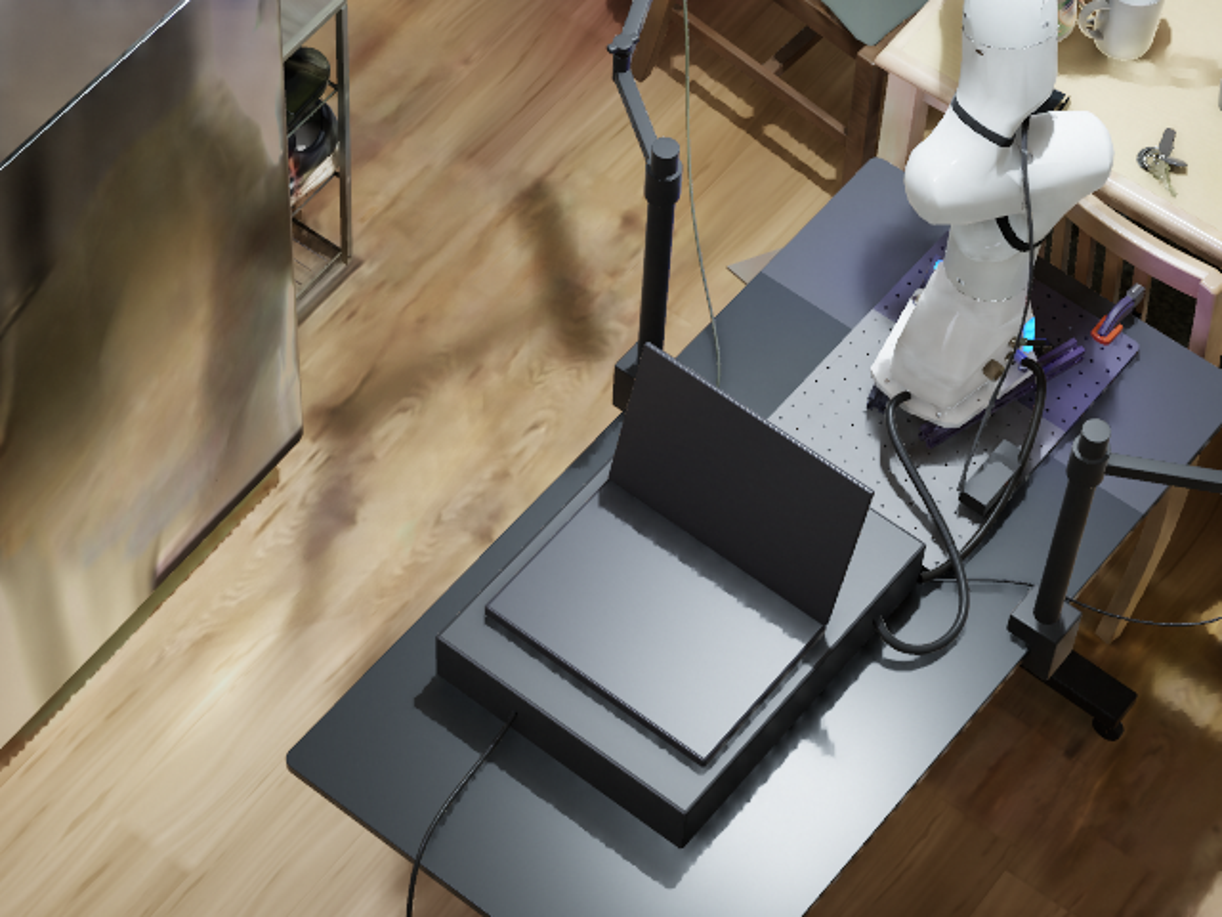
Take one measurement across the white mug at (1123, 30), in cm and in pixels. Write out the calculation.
Real size ≈ 10.0 cm
Opposite edges: (1083, 30), (1155, 30)
Size in the image = 1155 - 1083 = 72 px
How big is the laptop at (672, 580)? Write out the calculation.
Real size ≈ 37.4 cm
Opposite edges: (599, 693), (775, 426)
Size in the image = √((775 - 599)² + (693 - 426)²) = 320 px
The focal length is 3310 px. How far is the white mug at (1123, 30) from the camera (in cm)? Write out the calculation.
Distance from the camera = focal length × real size / size in the image = 3310 × 10.0 / 72 = 459.7 cm
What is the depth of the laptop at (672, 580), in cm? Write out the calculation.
Distance from the camera = focal length × real size / size in the image = 3310 × 37.4 / 320 = 386.9 cm
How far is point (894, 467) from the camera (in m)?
4.158
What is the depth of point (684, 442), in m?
3.904
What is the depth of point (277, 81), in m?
4.279
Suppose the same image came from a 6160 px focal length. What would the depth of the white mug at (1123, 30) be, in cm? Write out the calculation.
Distance from the camera = focal length × real size / size in the image = 6160 × 10.0 / 72 = 855.6 cm
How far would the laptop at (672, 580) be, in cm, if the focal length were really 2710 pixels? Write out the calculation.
Distance from the camera = focal length × real size / size in the image = 2710 × 37.4 / 320 = 316.7 cm
